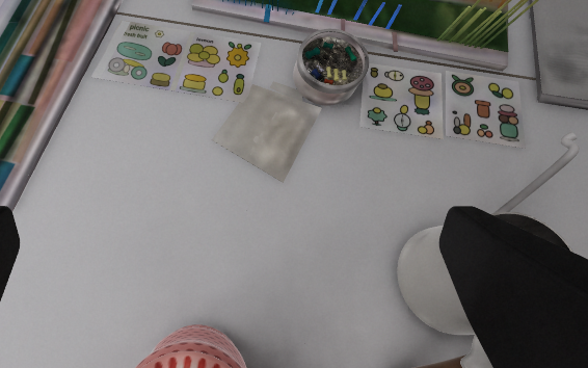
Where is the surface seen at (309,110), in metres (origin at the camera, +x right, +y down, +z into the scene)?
(0.010, -0.067, 0.381)

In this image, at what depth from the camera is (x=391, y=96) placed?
15.85 inches

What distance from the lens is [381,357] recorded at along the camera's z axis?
339 mm

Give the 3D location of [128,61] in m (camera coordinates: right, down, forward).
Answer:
(-0.157, -0.116, 0.367)

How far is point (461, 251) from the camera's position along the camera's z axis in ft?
0.281

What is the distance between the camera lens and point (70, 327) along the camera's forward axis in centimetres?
30.0

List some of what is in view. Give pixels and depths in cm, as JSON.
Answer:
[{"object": "translucent packet", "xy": [267, 130], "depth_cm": 36.7}, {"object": "cartoon sticker sheet", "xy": [388, 99], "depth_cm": 40.1}]

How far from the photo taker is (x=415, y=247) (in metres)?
0.340

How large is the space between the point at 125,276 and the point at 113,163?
0.314 feet

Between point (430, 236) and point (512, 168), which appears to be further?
point (512, 168)

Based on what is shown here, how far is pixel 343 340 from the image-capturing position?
0.337 meters

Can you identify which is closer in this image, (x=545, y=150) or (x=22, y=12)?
(x=22, y=12)

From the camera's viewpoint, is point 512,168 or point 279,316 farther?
point 512,168

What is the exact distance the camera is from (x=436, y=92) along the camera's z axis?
41.2cm

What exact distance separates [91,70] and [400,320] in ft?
1.119

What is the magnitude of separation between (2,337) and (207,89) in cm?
26.0

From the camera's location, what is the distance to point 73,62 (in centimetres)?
35.1

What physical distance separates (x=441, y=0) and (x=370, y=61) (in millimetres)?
99
